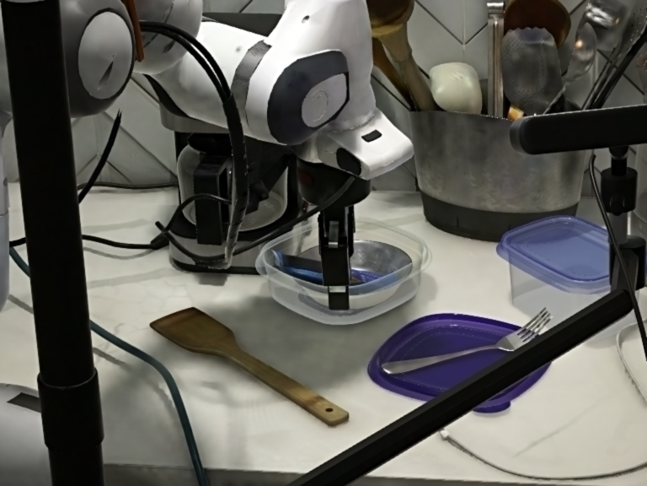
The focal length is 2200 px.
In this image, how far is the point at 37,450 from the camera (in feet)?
5.541

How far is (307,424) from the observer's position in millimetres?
2149

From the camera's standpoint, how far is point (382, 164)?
84.04 inches

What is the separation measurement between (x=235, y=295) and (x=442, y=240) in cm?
26.1

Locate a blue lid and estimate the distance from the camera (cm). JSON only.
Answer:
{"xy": [574, 248], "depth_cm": 232.0}

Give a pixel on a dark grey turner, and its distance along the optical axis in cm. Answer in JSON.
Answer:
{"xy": [519, 53], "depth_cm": 248.5}

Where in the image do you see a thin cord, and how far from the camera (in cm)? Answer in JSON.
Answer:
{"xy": [446, 435], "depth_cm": 210.8}

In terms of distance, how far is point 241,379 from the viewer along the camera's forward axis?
88.05 inches

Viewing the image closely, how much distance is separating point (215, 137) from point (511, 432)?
1.782ft

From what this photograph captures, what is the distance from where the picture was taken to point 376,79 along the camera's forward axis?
2573 mm

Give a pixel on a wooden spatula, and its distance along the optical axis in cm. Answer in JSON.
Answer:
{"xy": [216, 339], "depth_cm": 230.0}

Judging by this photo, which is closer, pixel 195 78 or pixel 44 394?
pixel 44 394

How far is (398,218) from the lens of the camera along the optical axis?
2569 millimetres

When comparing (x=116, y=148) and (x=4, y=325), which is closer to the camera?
(x=4, y=325)

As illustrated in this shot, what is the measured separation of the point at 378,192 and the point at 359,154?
50.4cm

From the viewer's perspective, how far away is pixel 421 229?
8.331 feet

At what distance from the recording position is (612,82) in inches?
95.69

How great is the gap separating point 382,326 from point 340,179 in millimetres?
211

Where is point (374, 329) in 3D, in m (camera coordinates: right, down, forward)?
(0.054, 0.091, 2.322)

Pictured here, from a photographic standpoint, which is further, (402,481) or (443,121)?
(443,121)

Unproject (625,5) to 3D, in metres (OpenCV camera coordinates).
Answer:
(0.334, -0.262, 2.430)
